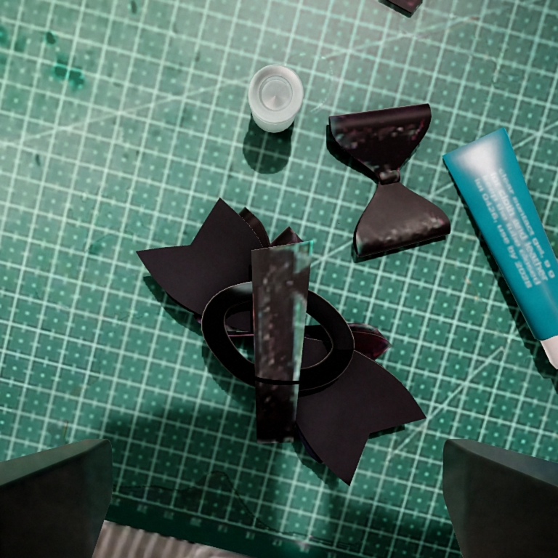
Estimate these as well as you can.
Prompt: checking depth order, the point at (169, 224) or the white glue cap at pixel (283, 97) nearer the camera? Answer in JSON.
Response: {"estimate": "white glue cap at pixel (283, 97)"}

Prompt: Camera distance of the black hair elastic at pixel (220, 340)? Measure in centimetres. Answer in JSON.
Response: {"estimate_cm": 18.9}

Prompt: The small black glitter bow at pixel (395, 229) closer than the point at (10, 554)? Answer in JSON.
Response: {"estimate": false}

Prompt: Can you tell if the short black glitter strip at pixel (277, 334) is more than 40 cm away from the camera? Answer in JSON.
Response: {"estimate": false}

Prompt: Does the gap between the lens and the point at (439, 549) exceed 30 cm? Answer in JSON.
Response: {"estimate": false}

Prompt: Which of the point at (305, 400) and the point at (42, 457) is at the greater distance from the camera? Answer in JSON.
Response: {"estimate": "point at (305, 400)"}

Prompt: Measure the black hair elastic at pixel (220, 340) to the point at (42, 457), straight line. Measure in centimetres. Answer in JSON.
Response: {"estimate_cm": 9.9}

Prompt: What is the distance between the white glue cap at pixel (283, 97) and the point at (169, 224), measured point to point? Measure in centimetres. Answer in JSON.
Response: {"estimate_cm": 6.1}

